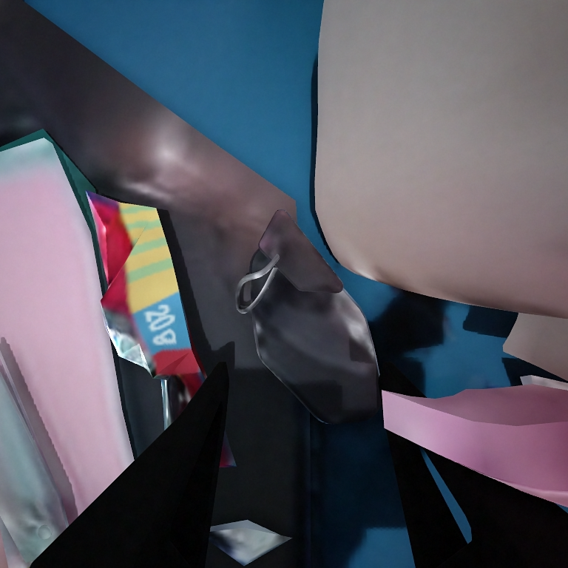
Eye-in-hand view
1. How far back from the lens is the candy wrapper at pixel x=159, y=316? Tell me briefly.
From where the picture was taken, the candy wrapper at pixel x=159, y=316 is about 12.8cm away.
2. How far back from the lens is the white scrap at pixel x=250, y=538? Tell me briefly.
From where the picture was taken, the white scrap at pixel x=250, y=538 is about 13.4cm away.
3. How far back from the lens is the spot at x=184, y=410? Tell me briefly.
From where the picture was taken, the spot at x=184, y=410 is about 9.3cm away.
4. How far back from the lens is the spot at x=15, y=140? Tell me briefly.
From where the picture was taken, the spot at x=15, y=140 is about 15.0cm away.
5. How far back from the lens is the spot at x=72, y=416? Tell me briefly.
From where the picture was taken, the spot at x=72, y=416 is about 14.2cm away.
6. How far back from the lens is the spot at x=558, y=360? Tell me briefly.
From where the picture was taken, the spot at x=558, y=360 is about 9.5cm away.
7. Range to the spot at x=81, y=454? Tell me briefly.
From where the picture was taken, the spot at x=81, y=454 is about 14.1cm away.
